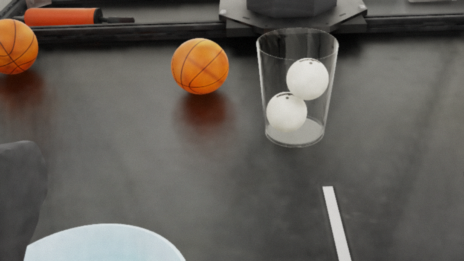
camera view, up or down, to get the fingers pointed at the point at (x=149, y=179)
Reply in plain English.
Down, as the camera sees it.
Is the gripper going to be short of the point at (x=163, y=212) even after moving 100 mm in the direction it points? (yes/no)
Yes
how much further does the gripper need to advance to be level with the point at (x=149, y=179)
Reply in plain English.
315 mm or so.
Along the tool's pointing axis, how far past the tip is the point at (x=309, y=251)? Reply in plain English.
222 mm or so.
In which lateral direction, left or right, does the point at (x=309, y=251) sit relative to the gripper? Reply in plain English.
Right.
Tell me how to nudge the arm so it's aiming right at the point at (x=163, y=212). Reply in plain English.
Translate 61 mm to the left and 201 mm down.
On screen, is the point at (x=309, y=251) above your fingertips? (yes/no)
No.
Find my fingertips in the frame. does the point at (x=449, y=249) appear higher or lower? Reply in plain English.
In the frame, the point at (x=449, y=249) appears lower than the fingertips.
